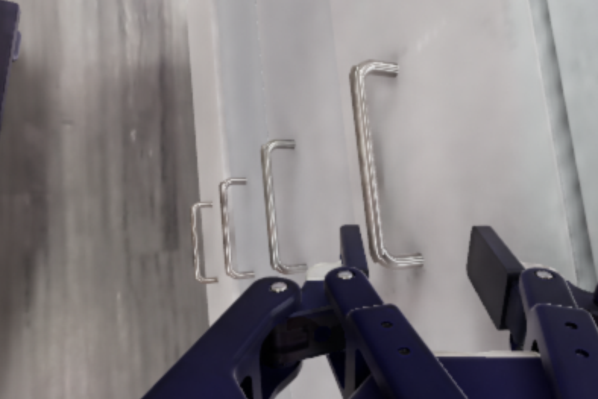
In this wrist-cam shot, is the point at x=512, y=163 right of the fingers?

Yes

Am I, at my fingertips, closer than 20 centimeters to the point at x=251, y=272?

No

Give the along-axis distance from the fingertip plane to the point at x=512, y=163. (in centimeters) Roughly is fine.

1 centimeter more.

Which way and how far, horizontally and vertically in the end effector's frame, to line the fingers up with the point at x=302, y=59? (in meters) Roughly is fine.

Shift 0.05 meters to the left and 0.06 meters up.

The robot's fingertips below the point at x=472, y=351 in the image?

No.

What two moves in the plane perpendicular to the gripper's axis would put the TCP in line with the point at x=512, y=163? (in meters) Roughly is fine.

To line the gripper up with the point at x=512, y=163 in its own frame, it should move 0.04 meters to the right and 0.03 meters up.

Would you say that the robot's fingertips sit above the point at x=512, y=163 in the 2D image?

No.

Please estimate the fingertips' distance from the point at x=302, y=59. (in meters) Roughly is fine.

Approximately 0.22 meters.

